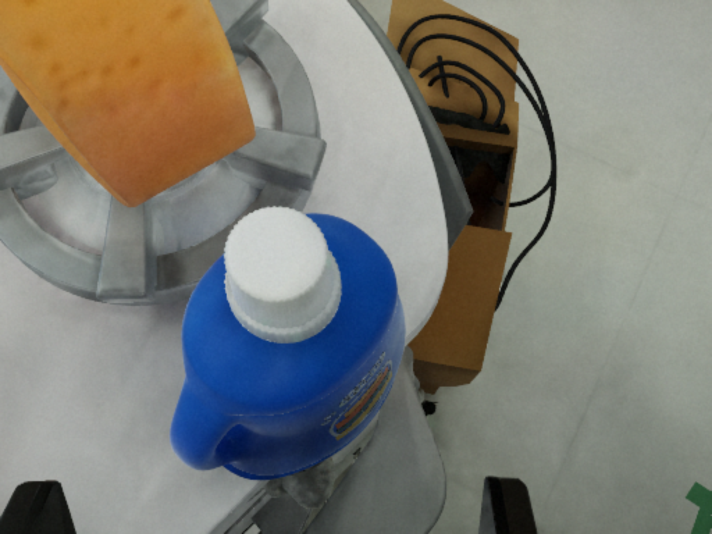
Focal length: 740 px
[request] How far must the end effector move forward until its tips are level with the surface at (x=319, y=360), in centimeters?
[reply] ~3.0 cm
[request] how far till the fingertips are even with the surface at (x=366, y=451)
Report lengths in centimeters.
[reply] ~25.5 cm
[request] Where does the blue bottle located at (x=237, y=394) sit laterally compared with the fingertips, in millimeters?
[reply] 12 mm to the left
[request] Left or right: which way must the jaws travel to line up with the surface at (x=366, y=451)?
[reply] right
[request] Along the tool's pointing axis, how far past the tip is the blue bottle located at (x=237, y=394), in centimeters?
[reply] ~2.6 cm
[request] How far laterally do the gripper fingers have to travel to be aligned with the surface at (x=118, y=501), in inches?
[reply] 2.5 in to the left
